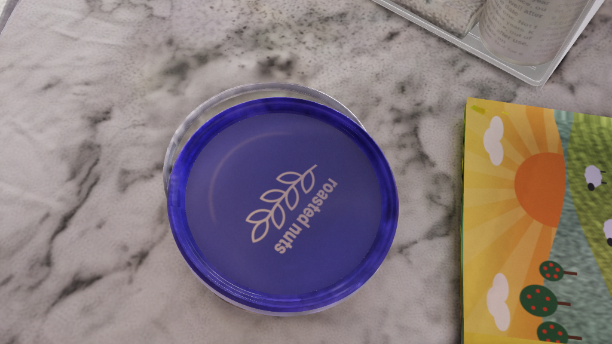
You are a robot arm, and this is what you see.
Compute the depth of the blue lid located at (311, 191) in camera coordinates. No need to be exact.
~21 cm
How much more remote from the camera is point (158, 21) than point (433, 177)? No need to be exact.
~5 cm
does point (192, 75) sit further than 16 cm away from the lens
yes
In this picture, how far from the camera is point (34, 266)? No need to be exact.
~26 cm
